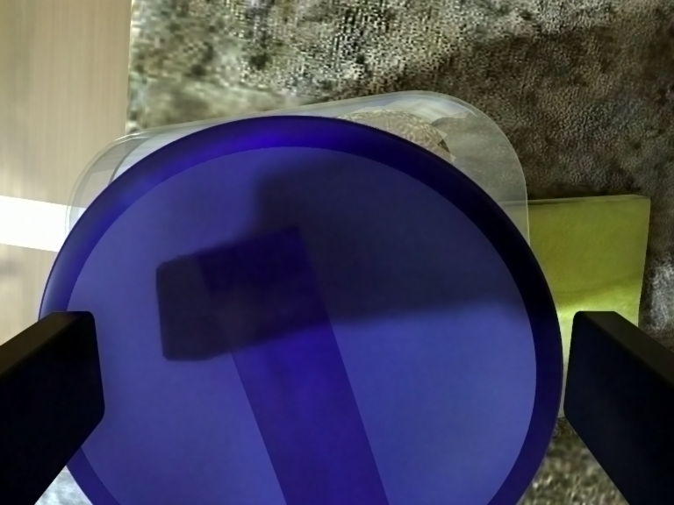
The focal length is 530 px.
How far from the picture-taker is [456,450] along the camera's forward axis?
0.377 feet

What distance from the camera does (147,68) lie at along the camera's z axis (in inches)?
10.38

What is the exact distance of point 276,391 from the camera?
11.3 centimetres

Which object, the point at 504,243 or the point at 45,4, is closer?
the point at 504,243

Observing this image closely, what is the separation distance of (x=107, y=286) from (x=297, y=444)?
0.053 meters

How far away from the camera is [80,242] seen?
0.106m

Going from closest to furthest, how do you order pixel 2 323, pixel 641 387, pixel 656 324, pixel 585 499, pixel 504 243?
pixel 641 387 < pixel 504 243 < pixel 656 324 < pixel 585 499 < pixel 2 323

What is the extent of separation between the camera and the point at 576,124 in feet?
0.864

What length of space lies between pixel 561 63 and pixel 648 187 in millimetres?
78

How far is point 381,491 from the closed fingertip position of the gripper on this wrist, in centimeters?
3.8

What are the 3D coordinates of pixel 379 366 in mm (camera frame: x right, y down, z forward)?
(9, 24, 111)

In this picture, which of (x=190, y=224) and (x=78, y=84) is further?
(x=78, y=84)

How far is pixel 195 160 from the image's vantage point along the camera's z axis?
0.334 ft

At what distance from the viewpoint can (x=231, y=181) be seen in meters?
0.103

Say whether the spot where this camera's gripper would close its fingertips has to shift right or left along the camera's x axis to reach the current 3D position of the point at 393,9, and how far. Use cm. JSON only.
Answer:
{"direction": "right", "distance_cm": 2.8}

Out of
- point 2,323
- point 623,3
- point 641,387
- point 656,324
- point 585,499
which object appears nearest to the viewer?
point 641,387

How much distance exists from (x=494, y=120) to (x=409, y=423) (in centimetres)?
19.3

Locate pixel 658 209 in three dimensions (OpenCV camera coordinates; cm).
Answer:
(16.6, -2.2, 27.2)

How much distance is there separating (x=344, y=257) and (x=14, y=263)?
36.8cm

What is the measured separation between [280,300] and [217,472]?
0.144 feet

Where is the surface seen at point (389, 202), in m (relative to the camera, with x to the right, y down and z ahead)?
(0.010, -0.010, 0.103)

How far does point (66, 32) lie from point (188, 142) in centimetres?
31.5

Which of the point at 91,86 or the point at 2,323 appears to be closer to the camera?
the point at 91,86

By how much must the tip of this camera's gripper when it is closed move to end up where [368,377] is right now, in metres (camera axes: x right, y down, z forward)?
(0.007, 0.009, 0.001)

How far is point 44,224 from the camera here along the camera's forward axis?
0.378 m

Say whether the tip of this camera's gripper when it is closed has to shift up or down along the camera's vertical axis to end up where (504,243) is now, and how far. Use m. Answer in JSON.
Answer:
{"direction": "up", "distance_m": 0.020}

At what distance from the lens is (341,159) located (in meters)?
0.101
